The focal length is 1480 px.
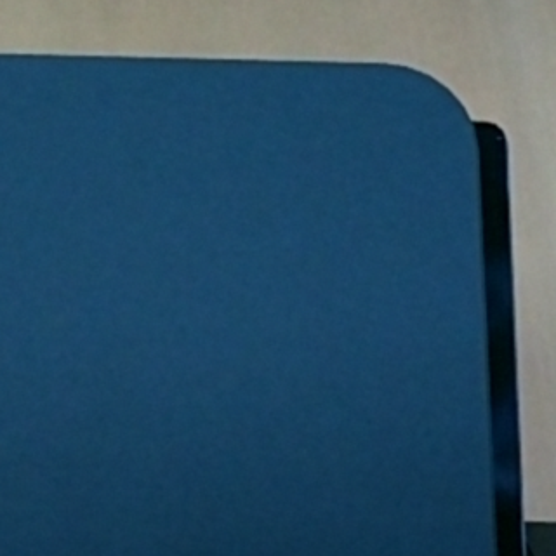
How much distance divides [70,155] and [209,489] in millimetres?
32

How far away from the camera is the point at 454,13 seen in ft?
1.010

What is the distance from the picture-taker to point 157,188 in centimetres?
12.8

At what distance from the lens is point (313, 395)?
123 mm

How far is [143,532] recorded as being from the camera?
0.390 feet

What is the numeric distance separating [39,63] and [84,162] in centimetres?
1.0

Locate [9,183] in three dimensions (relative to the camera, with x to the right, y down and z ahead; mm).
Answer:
(-23, -8, 127)

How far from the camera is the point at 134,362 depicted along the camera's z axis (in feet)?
0.404

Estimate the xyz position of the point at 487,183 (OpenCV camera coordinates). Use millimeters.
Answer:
(20, -9, 147)

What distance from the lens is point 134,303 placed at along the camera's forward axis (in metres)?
0.125

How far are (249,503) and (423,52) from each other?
0.198 meters

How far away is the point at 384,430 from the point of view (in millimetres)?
123

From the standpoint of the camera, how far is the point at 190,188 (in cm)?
12.8

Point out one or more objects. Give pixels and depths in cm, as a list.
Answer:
- blue square block [96, 445]: 12.1 cm
